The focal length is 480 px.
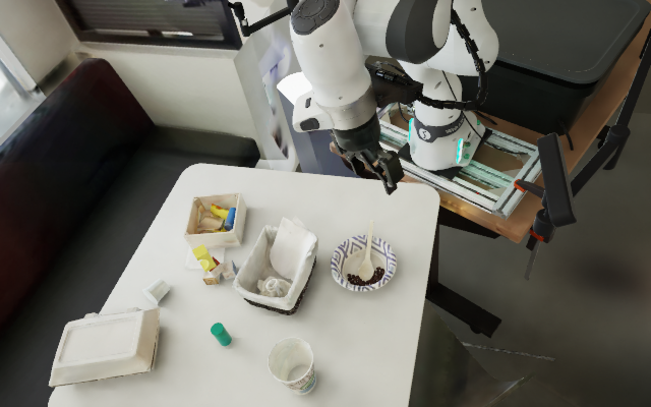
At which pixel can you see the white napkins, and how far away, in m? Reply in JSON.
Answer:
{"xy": [289, 244], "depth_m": 1.126}

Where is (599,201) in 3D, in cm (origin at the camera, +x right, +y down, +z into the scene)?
(114.1, -0.6, 200.2)

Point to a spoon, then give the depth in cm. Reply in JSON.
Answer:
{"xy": [366, 268], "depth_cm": 113.1}

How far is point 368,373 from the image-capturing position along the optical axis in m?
0.981

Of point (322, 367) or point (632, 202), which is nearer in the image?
point (322, 367)

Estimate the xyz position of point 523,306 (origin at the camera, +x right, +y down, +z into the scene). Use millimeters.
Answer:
(730, 381, 1775)

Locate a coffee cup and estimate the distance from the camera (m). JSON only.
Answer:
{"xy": [295, 374], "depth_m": 0.996}

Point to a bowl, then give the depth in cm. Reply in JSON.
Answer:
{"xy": [344, 263], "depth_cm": 114.9}

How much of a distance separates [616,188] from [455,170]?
46.81 inches

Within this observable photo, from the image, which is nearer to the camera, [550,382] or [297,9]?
[297,9]

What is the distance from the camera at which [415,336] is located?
1.016 m

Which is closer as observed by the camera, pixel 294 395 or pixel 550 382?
pixel 294 395

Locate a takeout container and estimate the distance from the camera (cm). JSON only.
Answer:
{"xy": [120, 344], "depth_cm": 102.5}

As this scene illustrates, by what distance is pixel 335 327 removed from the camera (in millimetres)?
1057

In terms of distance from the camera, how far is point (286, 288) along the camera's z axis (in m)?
1.087

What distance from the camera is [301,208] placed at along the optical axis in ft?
4.225

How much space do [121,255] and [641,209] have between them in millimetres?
1999

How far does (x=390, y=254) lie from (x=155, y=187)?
1052mm

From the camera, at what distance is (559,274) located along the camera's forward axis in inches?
72.11

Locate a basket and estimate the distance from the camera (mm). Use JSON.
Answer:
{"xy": [261, 270], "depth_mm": 1160}

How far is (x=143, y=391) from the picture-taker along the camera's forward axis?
1.032 m

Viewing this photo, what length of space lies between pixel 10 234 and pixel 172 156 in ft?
2.019

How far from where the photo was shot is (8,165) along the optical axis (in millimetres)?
1478
